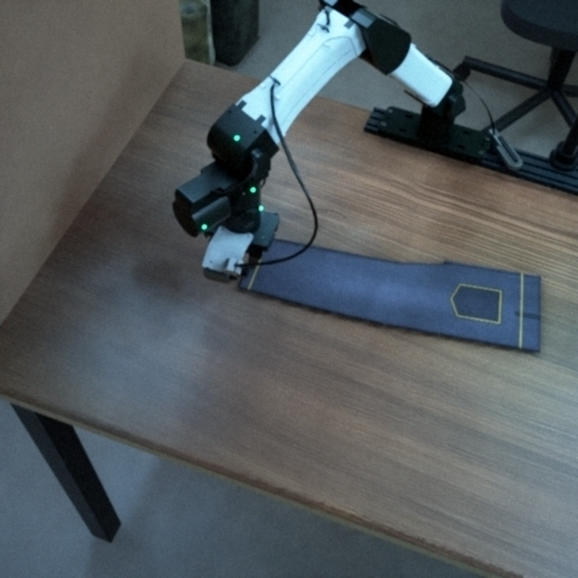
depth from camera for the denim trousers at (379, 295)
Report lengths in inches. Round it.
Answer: around 47 inches
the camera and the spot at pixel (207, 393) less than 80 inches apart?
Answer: yes
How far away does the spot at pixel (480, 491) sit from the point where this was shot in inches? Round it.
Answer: around 40 inches
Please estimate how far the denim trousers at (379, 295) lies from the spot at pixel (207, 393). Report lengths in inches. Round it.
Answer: around 12 inches
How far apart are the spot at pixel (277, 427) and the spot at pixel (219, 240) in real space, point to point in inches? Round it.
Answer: around 11 inches
